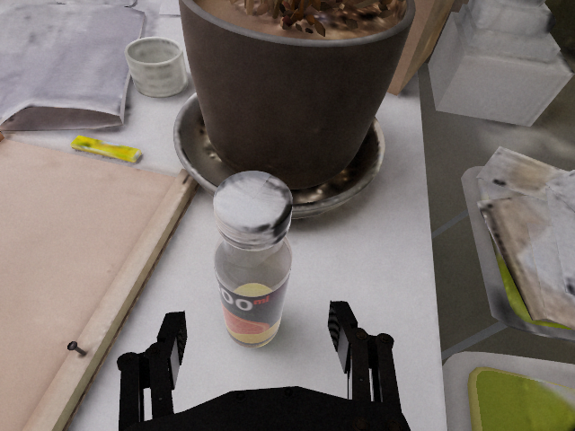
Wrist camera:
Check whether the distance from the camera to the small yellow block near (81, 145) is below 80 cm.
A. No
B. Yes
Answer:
B
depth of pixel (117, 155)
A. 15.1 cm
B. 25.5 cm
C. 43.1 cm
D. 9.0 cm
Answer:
C
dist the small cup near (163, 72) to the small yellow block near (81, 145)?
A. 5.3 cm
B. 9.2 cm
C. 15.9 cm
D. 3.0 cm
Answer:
C
